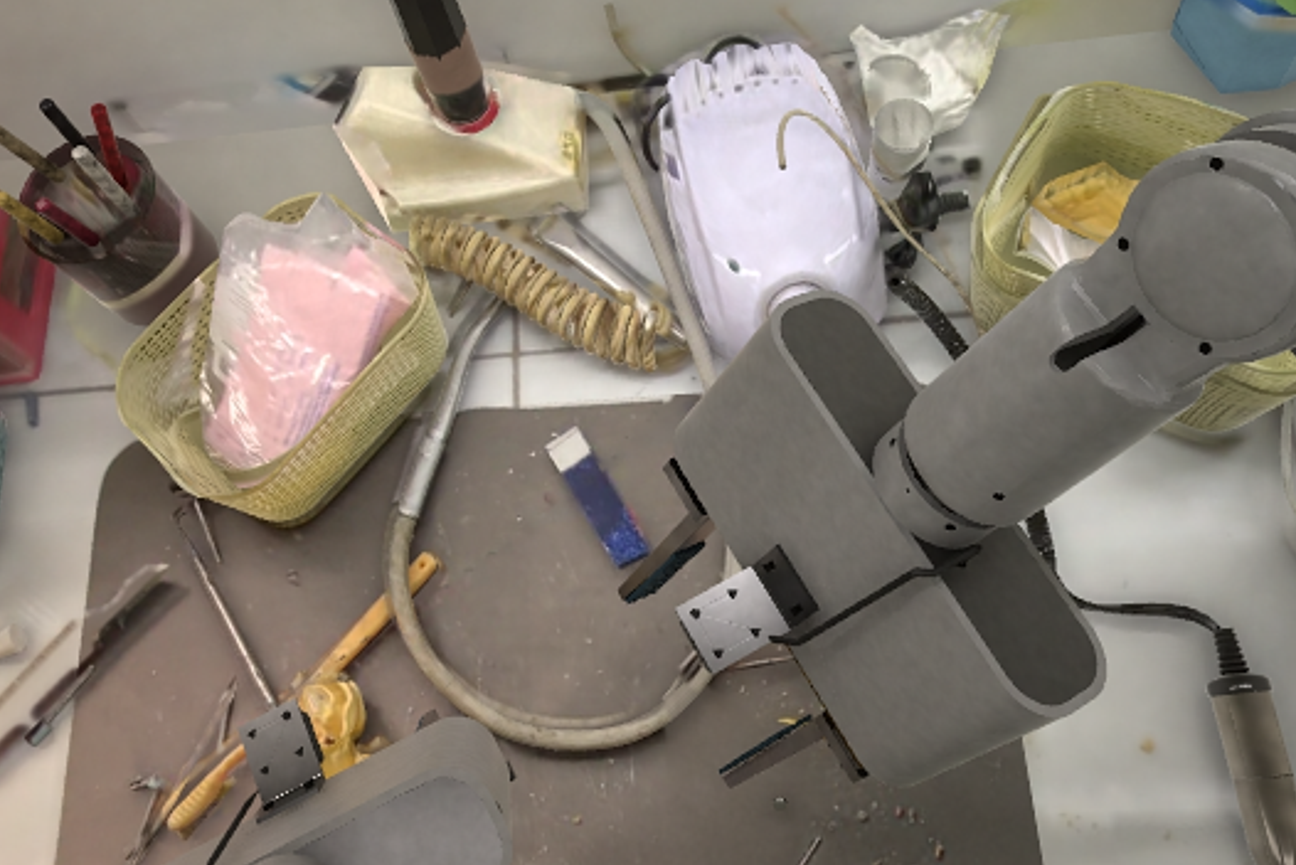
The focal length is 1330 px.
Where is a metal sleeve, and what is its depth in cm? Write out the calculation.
Pixel: (422, 476)
Edge pixels: (403, 512), (497, 295)
Apparent size = √((497 − 403)² + (512 − 295)²) = 236 px
True size ≈ 13.2 cm
Distance = focal length × true size ÷ apparent size = 1330 × 13.2 ÷ 236 = 74.4 cm
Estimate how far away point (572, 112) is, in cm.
75.6
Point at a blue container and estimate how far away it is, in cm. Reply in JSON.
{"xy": [1223, 43], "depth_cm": 70.7}
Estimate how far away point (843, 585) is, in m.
0.465
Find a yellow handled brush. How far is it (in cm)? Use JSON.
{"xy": [380, 607], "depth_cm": 69.4}
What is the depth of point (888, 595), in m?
0.448
